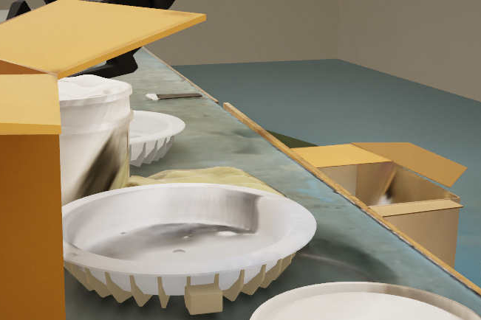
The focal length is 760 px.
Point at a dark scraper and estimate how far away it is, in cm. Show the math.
Position in the image: (172, 96)
Endpoints: (148, 97), (202, 96)
Size in pixels = √((202 - 148)² + (97 - 96)²) = 54 px
Actual size ≈ 7.7 cm
Distance from the camera = focal length × actual size / size in pixels = 760 × 7.7 / 54 = 108.4 cm
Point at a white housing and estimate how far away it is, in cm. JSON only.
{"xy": [183, 258], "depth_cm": 46.8}
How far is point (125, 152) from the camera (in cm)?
55.6
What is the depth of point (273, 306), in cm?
40.7
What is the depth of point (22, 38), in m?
0.368
